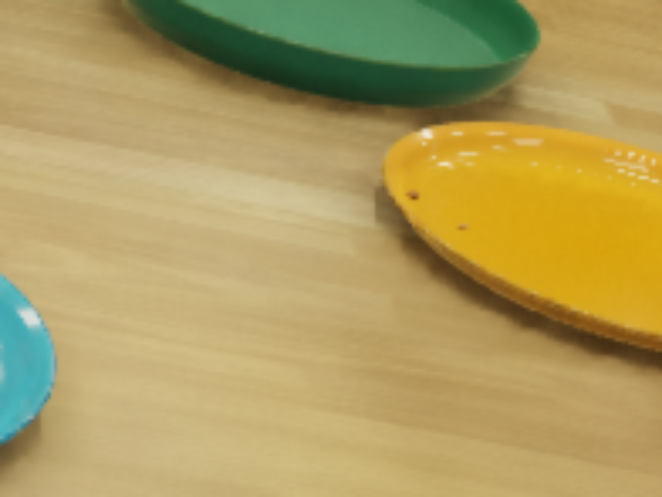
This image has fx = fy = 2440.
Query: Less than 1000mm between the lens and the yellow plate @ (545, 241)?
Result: yes
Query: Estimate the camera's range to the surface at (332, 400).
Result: around 713mm
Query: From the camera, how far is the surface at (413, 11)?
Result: around 1074mm
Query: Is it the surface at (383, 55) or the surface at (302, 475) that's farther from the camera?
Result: the surface at (383, 55)
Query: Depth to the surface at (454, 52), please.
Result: around 1036mm
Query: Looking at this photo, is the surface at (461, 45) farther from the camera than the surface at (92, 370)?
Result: yes
